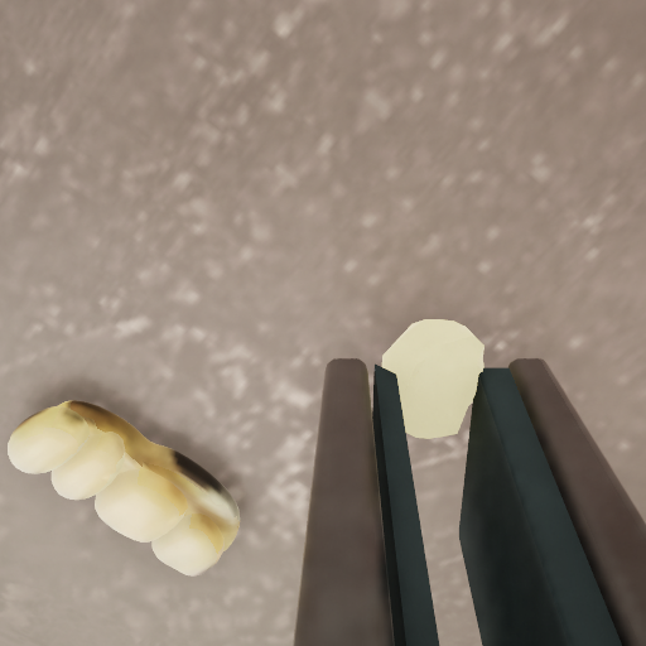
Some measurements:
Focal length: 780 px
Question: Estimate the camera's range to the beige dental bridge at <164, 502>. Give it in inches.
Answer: The depth is 4.2 in.

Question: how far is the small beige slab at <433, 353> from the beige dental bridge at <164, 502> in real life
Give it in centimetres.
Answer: Roughly 5.3 cm.

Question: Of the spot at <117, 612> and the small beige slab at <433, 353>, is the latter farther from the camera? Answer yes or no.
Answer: no

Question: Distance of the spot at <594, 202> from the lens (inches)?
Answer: Around 3.8 in.

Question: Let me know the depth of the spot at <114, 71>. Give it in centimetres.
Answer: That's 9.0 cm.

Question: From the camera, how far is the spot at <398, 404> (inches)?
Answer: Approximately 2.7 in.

